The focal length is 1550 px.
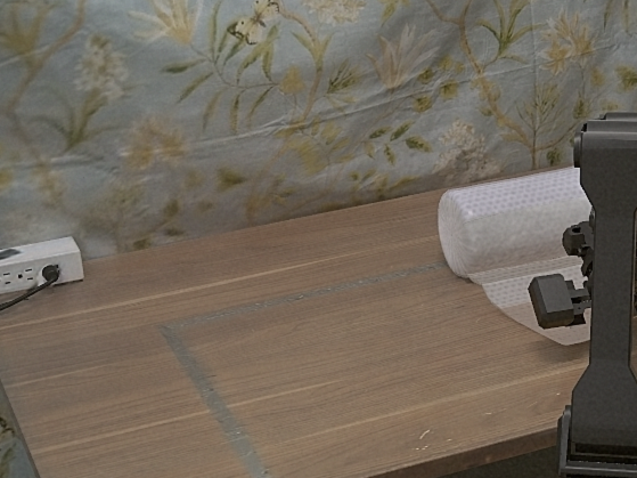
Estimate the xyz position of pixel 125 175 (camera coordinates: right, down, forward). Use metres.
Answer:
(-0.268, -0.089, 2.187)

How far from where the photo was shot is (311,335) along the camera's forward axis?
1972 mm

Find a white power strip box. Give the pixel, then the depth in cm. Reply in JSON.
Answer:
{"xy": [19, 262], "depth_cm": 214.1}

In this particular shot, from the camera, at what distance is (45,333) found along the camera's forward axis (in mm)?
2033

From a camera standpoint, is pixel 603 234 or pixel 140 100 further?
pixel 140 100

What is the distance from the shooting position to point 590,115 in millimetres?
2497

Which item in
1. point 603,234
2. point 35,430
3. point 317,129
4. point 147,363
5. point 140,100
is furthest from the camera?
point 317,129

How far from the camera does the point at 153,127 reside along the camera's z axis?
2.155 m

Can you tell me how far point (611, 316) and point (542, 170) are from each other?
1023mm

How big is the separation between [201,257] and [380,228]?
267mm

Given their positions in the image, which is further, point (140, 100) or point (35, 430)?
point (140, 100)

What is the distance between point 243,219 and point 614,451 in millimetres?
967

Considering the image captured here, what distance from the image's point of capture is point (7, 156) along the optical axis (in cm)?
211.9

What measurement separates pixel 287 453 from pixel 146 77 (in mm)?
632

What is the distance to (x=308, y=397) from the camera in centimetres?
182.2

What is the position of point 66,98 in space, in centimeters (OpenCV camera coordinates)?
(-33.3, -18.6, 208.1)

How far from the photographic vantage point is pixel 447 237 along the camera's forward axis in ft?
6.913

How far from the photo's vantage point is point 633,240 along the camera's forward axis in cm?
145.6
